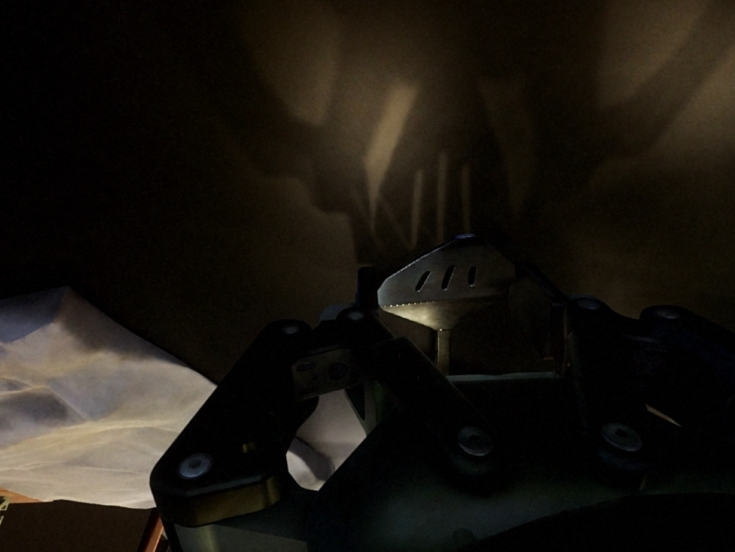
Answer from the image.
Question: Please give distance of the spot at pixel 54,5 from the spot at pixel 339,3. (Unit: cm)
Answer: Close to 6.4 cm.

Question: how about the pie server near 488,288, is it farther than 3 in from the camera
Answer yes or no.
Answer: Yes

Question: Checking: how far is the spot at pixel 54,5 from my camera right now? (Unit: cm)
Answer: 9.3 cm, roughly.

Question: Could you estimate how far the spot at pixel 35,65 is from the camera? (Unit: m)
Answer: I'd estimate 0.104 m.

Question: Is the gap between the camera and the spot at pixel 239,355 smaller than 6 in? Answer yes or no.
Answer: No

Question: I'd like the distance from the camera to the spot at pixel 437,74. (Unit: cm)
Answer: Approximately 11.0 cm.

